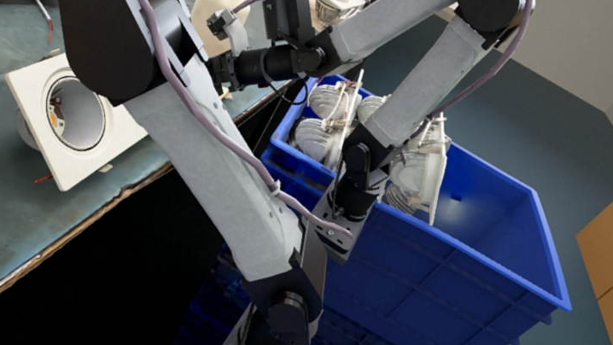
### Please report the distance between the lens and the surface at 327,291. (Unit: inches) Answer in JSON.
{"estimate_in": 44.8}

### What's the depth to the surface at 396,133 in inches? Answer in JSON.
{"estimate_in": 28.4}

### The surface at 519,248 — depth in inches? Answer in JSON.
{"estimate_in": 49.6}

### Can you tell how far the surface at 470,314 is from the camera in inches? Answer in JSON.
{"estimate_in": 42.3}

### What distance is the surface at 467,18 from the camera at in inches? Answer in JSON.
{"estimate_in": 24.3}

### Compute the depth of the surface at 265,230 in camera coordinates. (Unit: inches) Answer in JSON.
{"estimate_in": 17.2}

